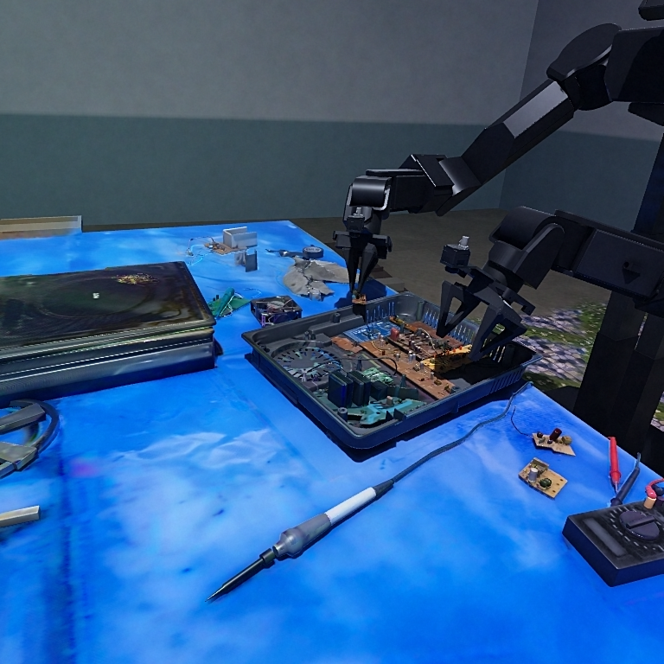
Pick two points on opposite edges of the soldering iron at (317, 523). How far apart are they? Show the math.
Physical size ~ 20.0 cm
Endpoints: (209, 596), (377, 484)
Apparent size = sqrt((377 - 209)**2 + (596 - 484)**2) = 202 px
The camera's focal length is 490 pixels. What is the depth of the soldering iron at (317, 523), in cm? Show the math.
Distance from the camera = focal length * physical size / apparent size = 490 * 20.0 / 202 = 48.5 cm
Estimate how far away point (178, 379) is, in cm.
72.5
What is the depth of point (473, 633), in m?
0.400
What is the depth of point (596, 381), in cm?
117.7
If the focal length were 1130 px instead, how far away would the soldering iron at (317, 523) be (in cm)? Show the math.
Distance from the camera = focal length * physical size / apparent size = 1130 * 20.0 / 202 = 111.9 cm
